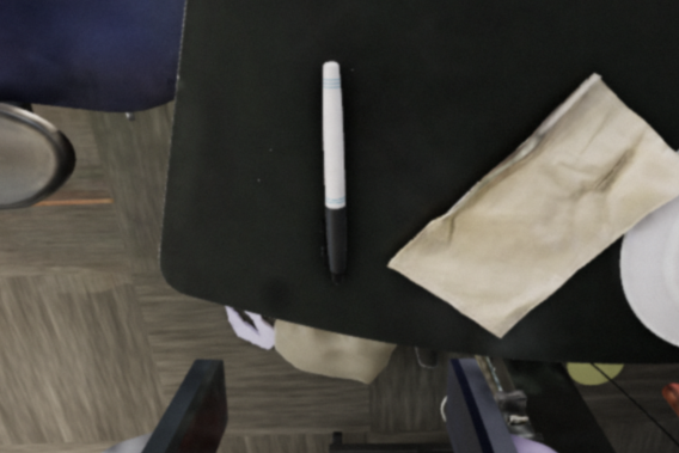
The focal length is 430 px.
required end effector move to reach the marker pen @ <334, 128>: left: 7 millimetres, up: 64 millimetres, forward: 126 millimetres
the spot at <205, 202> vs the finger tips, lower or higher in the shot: higher
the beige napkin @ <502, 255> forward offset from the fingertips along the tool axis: 150 millimetres
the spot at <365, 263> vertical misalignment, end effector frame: down: 28 millimetres
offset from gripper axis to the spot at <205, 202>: left: 90 millimetres, up: 16 millimetres
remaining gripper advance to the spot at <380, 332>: 161 millimetres
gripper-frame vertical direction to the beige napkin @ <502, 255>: down
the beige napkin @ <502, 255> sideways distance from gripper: right: 101 millimetres
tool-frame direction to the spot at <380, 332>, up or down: down
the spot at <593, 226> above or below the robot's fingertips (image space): above
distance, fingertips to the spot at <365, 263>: 155 millimetres
